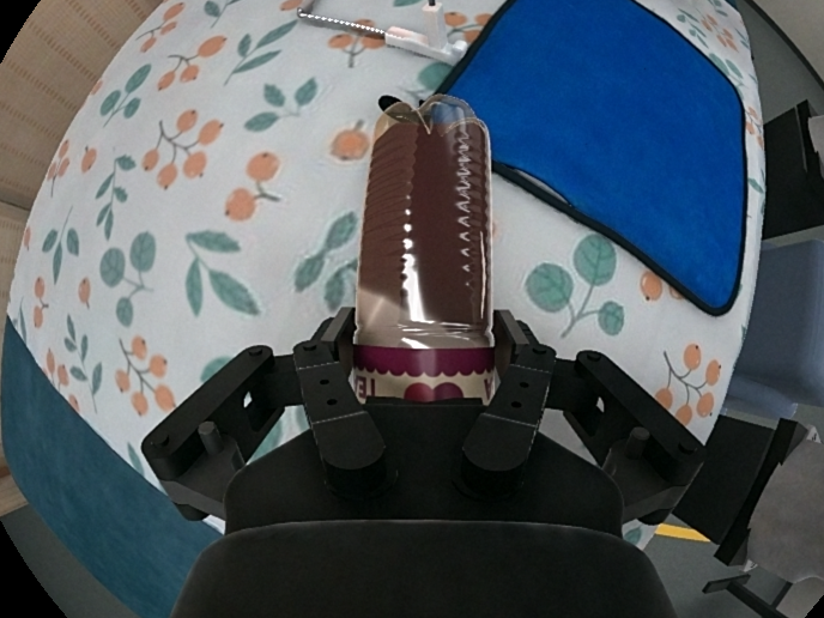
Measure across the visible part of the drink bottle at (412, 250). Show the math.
True span ≈ 5.5 cm
Edge pixels: (359, 250), (492, 250)
Span in the image = 492 − 359 = 133 px
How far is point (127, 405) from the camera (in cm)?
17.4
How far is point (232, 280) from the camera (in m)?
0.189
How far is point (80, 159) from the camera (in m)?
0.178
